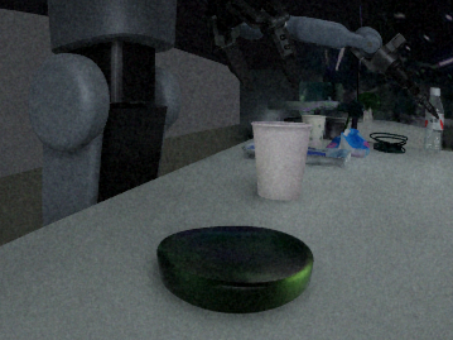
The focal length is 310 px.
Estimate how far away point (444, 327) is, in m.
0.12
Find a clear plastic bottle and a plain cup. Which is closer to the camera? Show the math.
Clear plastic bottle: at (435, 135), depth ≈ 64.9 cm
Plain cup: at (280, 182), depth ≈ 34.2 cm
Comparison: 34.2 < 64.9
Answer: plain cup
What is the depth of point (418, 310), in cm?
13.5
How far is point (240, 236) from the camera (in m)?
0.23
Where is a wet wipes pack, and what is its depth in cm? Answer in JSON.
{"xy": [341, 159], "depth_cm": 51.7}
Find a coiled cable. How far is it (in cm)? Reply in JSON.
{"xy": [389, 144], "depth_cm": 76.9}
